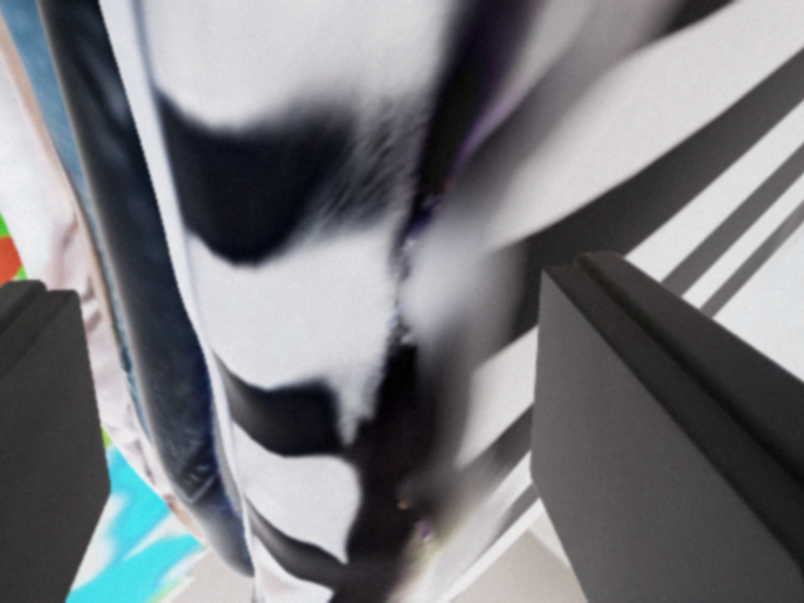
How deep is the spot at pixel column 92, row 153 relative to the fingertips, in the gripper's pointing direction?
68 mm forward.
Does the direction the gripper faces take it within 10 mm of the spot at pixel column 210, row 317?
Nope.
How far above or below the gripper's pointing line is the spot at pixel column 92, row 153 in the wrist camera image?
Go 10 mm up.
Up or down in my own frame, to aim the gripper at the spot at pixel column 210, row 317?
In the gripper frame, pointing straight at the spot at pixel column 210, row 317 requires the gripper to move down.
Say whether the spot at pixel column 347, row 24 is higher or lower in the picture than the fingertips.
In the picture, the spot at pixel column 347, row 24 appears higher than the fingertips.
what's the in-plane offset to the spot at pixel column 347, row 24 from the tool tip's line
The move is 4 mm right and 32 mm up.
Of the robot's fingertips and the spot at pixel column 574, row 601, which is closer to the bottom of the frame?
The spot at pixel column 574, row 601 is nearer the bottom of the frame than the robot's fingertips.
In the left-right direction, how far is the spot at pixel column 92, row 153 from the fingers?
Approximately 39 mm left.
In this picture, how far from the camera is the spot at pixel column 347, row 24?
Roughly 103 mm from the viewpoint.
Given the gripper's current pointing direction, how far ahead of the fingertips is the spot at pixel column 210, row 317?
60 mm or so.
